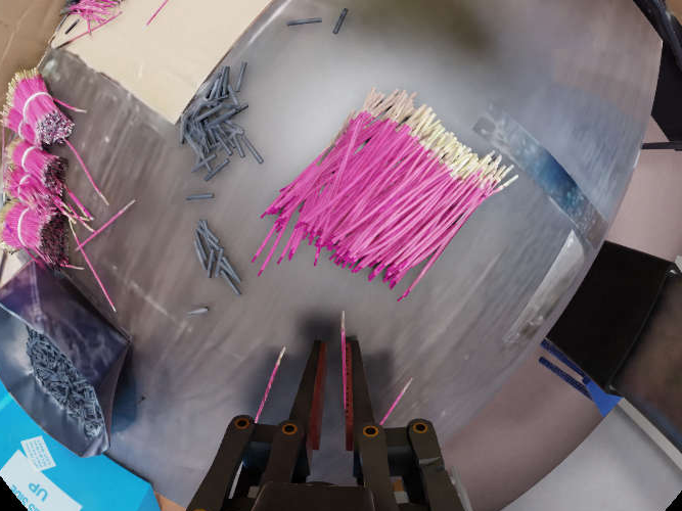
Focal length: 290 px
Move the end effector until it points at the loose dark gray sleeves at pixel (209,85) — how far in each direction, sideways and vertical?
left: 0.078 meters, then up: 0.170 meters
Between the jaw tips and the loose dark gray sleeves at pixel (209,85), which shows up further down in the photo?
the jaw tips
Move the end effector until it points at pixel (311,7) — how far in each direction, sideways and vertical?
left: 0.016 meters, then up: 0.223 meters
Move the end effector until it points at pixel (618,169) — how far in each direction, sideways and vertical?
right: 0.228 meters, then up: 0.130 meters
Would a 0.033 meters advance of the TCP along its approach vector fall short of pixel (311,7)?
no
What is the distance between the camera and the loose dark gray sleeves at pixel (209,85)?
0.152 meters
